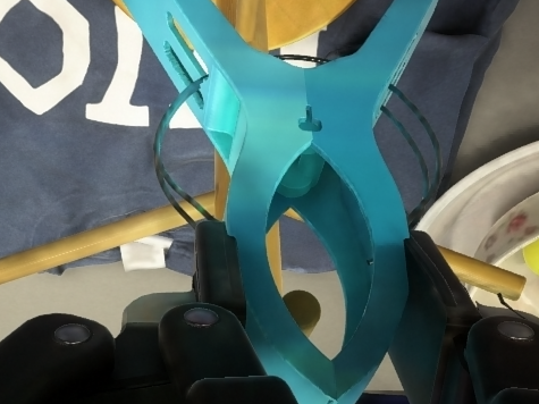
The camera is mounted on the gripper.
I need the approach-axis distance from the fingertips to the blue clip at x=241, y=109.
1.8 cm
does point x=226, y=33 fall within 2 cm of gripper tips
No
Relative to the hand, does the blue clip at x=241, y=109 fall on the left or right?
Left
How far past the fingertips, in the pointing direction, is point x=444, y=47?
34.2 cm
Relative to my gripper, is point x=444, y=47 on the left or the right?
Right
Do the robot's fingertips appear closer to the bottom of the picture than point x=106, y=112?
Yes
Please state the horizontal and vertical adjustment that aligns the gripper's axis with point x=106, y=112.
6.7 cm to the left; 8.2 cm down
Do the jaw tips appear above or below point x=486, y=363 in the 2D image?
Above
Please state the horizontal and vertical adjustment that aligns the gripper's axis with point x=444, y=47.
12.5 cm to the right; 2.6 cm down
